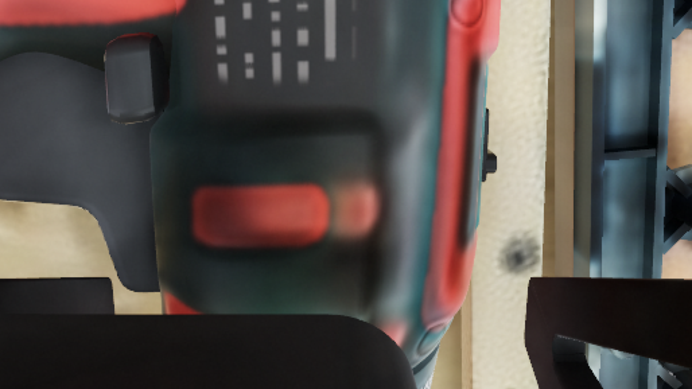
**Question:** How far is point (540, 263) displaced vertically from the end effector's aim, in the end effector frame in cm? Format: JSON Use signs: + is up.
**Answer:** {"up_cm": 0.3}

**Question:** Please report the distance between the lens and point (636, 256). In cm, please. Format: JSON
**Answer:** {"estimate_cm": 13.3}

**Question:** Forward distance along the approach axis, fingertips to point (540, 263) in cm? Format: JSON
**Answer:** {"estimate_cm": 1.8}

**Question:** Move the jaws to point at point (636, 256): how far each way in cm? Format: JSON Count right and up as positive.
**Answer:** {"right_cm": 6.9, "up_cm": 0.6}

